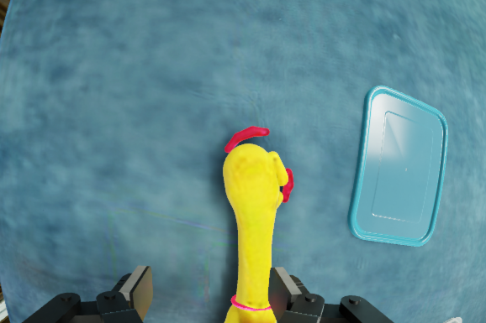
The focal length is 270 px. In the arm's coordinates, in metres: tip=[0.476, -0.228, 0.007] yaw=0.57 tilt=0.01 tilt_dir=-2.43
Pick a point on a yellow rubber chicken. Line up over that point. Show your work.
Yellow rubber chicken: at (242, 177)
Where the gripper would land: (211, 246)
Offset right in the image ≈ 0.020 m
Offset up in the image ≈ 0.057 m
Image right, in the arm's axes = (cos(yaw), sin(yaw)) = (cos(0.57), sin(0.57)) = (0.842, 0.540)
Image up, in the arm's axes = (-sin(yaw), cos(yaw)) = (-0.540, 0.842)
Move = offset right * image right + offset up * image up = 0.020 * (0.842, 0.540) + 0.057 * (-0.540, 0.842) = (-0.014, 0.059) m
New position = tip + move = (0.476, -0.228) + (-0.014, 0.059) = (0.462, -0.169) m
Length of the move = sqrt((-0.014)^2 + 0.059^2) = 0.061 m
Already lined up (within 0.02 m)? 0.061 >= 0.02, so no
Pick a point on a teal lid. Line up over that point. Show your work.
Teal lid: at (398, 169)
Where the gripper would land: (211, 246)
Offset right in the image ≈ 0.170 m
Offset up in the image ≈ 0.068 m
Image right, in the arm's axes = (cos(yaw), sin(yaw)) = (cos(0.57), sin(0.57)) = (0.842, 0.540)
Image up, in the arm's axes = (-sin(yaw), cos(yaw)) = (-0.540, 0.842)
Move = offset right * image right + offset up * image up = 0.170 * (0.842, 0.540) + 0.068 * (-0.540, 0.842) = (0.106, 0.149) m
New position = tip + move = (0.476, -0.228) + (0.106, 0.149) = (0.582, -0.079) m
Length of the move = sqrt(0.106^2 + 0.149^2) = 0.183 m
Already lined up (within 0.02 m)? 0.183 >= 0.02, so no
